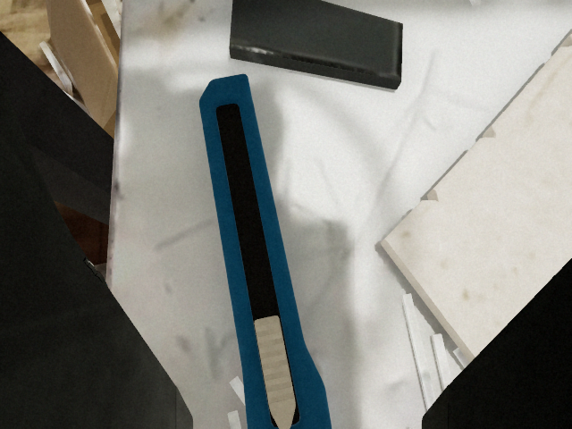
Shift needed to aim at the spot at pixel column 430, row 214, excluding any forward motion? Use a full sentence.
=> For the TCP to aim directly at the spot at pixel column 430, row 214, the required in-plane correction is 4.6 centimeters to the right and 4.4 centimeters up.
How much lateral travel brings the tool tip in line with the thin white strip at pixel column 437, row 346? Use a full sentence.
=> The side offset from the fingertips to the thin white strip at pixel column 437, row 346 works out to 4.8 centimeters to the right.
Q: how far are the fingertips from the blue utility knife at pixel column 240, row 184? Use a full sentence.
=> The distance from the fingertips to the blue utility knife is 7.8 centimeters.
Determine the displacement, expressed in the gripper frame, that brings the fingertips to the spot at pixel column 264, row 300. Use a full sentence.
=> The displacement from the fingertips to the spot at pixel column 264, row 300 in the end-effector frame is 1.1 centimeters to the left, 1.6 centimeters up and 4.2 centimeters forward.
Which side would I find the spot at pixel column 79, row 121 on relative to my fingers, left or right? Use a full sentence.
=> With respect to the fingers, the spot at pixel column 79, row 121 is located on the left.
